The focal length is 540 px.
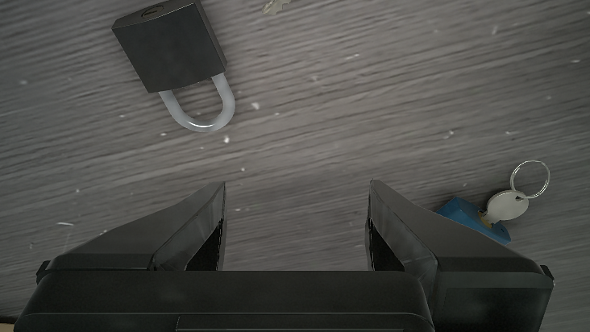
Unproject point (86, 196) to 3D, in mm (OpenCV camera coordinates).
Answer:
(-96, 14, 252)

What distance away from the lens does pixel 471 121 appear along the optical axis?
227mm

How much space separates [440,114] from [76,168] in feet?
0.524

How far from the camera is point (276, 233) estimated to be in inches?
10.59

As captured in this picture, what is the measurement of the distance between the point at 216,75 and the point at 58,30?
60mm

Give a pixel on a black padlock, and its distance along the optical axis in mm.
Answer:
[164,30], 186 mm

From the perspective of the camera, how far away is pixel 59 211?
10.17 inches

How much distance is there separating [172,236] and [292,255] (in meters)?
0.172

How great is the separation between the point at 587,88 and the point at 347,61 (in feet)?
0.321

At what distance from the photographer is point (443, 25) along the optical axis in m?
0.200

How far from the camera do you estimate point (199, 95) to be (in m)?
0.218

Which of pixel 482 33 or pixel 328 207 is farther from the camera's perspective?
pixel 328 207

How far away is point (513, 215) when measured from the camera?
0.251 metres

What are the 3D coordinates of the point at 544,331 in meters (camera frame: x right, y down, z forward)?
(0.149, 0.099, 0.325)

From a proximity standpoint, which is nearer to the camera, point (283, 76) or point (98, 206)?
point (283, 76)

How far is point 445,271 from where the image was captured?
0.098 metres

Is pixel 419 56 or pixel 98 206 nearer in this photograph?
pixel 419 56

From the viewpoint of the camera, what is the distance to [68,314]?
3.54 inches
